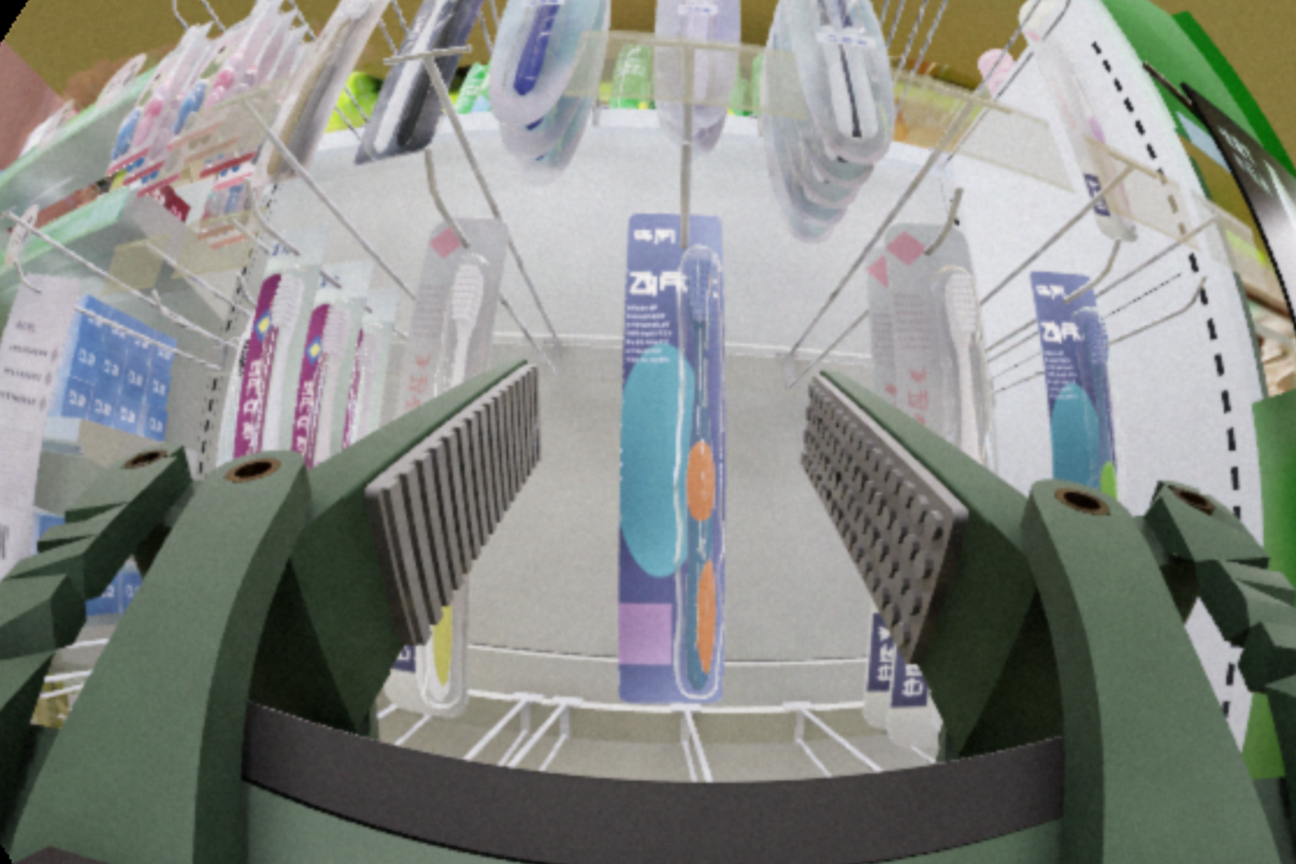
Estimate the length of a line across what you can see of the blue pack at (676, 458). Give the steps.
True size ≈ 4.5 cm
Opposite edges: (617, 458), (726, 458)
Apparent size = 726 − 617 = 109 px
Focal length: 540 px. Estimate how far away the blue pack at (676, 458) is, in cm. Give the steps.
Depth = focal length × true size ÷ apparent size = 540 × 4.5 ÷ 109 = 22.3 cm
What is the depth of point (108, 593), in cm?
33.6
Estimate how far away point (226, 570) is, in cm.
2.5
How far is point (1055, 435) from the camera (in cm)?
23.4
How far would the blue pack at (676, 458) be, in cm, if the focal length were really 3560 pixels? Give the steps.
Depth = focal length × true size ÷ apparent size = 3560 × 4.5 ÷ 109 = 147.0 cm
